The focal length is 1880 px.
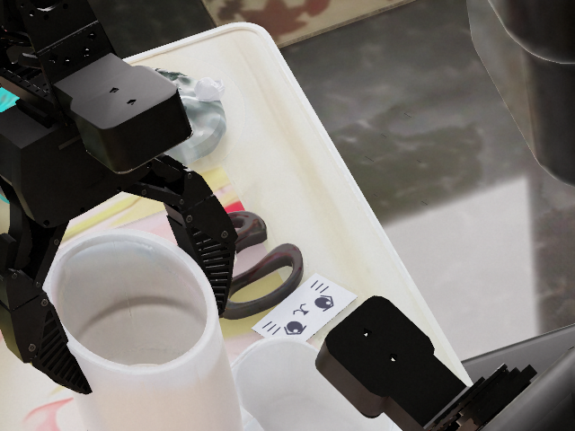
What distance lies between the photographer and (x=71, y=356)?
3.603 feet

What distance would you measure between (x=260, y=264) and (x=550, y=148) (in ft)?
1.088

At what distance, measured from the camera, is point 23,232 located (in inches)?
41.74

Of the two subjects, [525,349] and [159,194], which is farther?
[525,349]

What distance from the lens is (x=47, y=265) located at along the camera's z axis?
1.070 m

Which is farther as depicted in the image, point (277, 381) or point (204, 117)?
point (204, 117)

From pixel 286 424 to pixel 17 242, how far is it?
32.2 centimetres

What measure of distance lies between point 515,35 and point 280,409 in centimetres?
39.8

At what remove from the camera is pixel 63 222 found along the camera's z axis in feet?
3.447

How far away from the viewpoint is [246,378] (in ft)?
4.309

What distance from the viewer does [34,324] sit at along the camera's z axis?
3.541ft

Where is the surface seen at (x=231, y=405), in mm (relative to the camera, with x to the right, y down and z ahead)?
(-34, 115, 1137)

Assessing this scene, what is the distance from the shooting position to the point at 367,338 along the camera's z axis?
100.8 cm

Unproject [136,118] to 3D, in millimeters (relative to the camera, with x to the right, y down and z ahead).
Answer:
(-76, -48, 943)

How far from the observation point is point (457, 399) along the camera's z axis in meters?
0.997

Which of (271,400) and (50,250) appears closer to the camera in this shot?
(50,250)

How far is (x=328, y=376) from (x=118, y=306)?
0.740 feet
